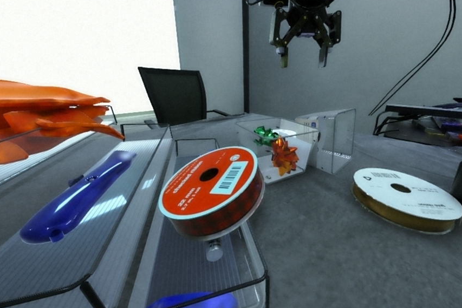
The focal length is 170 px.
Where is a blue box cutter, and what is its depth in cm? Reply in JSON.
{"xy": [85, 195], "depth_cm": 12.7}
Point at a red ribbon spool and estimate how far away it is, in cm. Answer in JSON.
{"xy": [219, 180], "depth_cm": 14.8}
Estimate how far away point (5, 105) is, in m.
0.130
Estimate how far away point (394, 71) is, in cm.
168.6
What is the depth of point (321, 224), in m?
0.176
